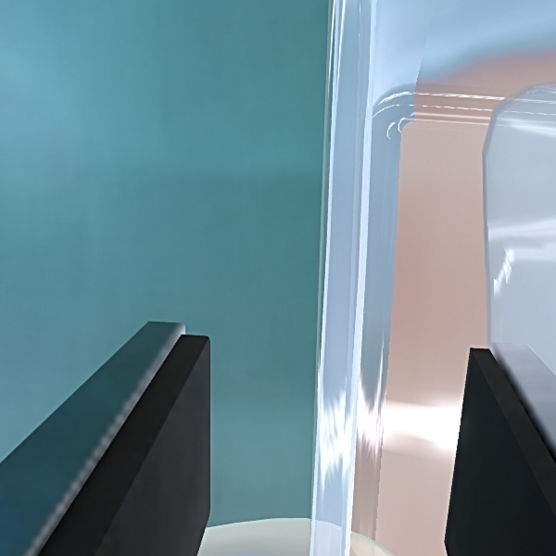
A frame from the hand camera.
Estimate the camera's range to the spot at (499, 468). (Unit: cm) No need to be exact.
5 cm

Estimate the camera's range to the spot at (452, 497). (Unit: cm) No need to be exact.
7 cm

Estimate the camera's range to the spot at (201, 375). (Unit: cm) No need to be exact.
7 cm

